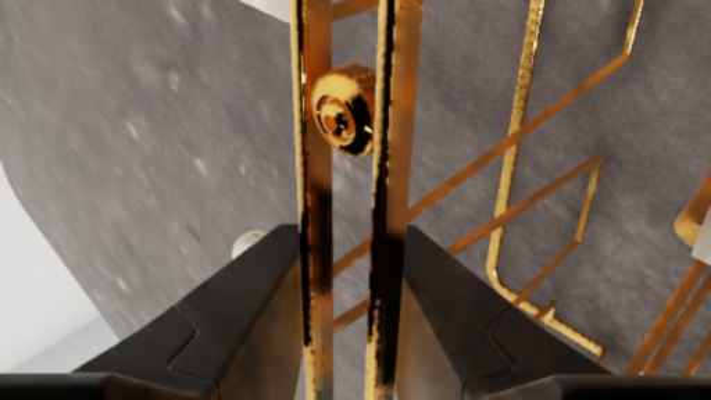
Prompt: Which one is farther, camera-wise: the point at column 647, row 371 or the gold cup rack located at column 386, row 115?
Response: The point at column 647, row 371 is the farther one.

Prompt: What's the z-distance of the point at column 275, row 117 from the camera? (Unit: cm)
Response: Its depth is about 41.6 cm.

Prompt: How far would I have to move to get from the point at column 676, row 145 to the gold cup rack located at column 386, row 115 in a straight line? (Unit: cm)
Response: The distance is about 20.5 cm.

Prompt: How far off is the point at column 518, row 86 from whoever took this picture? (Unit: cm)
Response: Maybe 28.6 cm.

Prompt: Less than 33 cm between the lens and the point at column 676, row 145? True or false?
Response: True.

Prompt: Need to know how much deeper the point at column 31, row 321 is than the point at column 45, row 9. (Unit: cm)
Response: By about 78.3 cm.

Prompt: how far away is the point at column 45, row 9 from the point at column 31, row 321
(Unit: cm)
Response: Roughly 93.1 cm.

